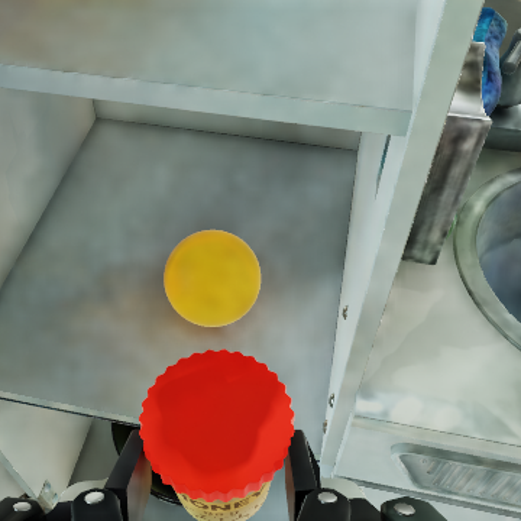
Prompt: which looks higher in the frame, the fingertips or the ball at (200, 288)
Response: The ball at (200, 288)

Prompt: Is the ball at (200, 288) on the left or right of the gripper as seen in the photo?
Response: Left

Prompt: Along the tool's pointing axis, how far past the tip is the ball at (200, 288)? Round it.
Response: 7 inches

